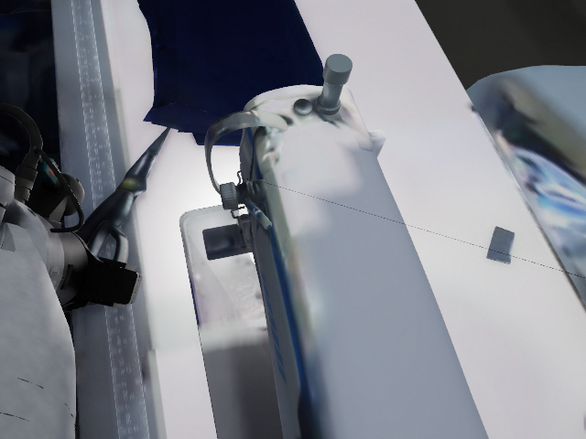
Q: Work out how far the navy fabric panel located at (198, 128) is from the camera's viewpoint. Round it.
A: 55 cm
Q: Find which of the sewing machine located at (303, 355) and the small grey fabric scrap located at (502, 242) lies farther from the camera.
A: The small grey fabric scrap
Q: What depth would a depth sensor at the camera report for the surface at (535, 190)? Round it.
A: 68 cm
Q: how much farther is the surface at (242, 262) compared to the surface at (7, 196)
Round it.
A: 27 cm
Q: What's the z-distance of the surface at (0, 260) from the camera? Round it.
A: 16 cm
